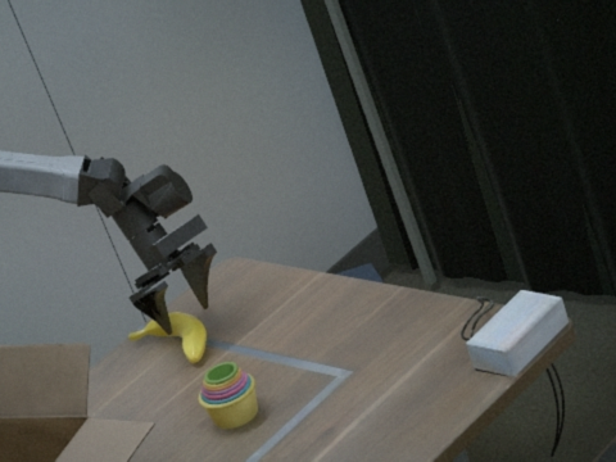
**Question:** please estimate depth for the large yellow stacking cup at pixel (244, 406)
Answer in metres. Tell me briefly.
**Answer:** About 3.19 meters.

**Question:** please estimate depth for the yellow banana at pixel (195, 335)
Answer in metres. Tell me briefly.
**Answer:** About 3.41 meters.

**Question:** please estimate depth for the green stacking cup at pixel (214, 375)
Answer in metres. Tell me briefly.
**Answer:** About 3.21 meters.

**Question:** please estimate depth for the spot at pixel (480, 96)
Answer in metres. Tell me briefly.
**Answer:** About 4.76 meters.

